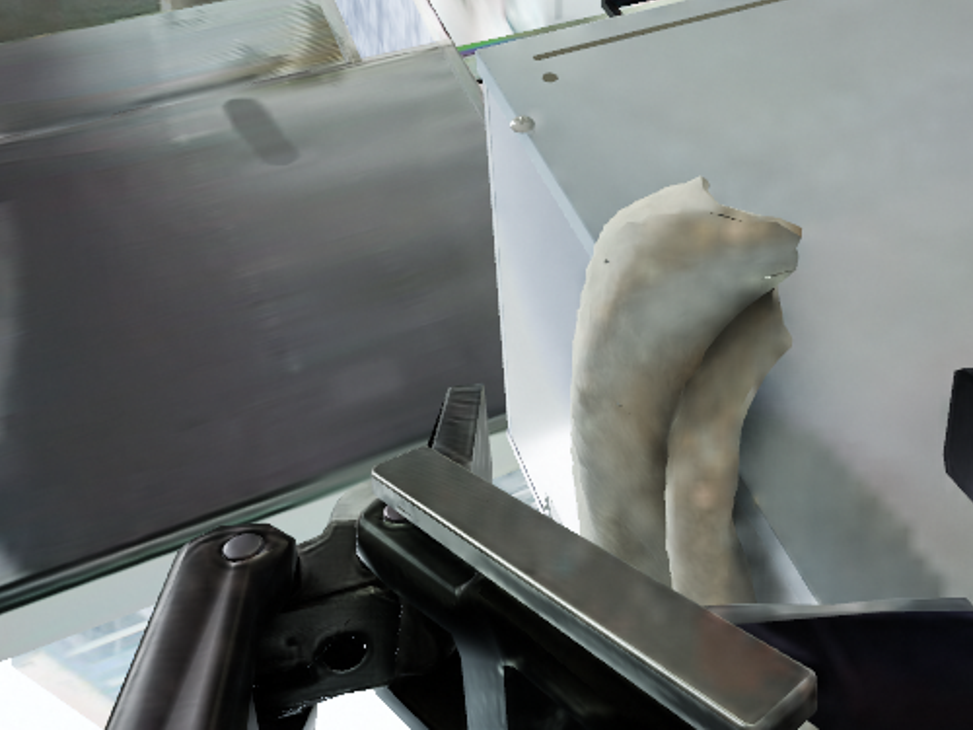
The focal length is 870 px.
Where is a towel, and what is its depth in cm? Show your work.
Location: (672, 448)
Edge pixels: (572, 373), (752, 398)
Size in the image = sqrt((752 - 572)^2 + (398 - 373)^2) = 182 px
Physical size: about 4.2 cm
Distance from the camera = focal length * physical size / size in the image = 870 * 4.2 / 182 = 20.1 cm
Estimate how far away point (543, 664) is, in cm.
8.1
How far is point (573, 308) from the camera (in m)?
0.286
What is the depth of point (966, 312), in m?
0.225
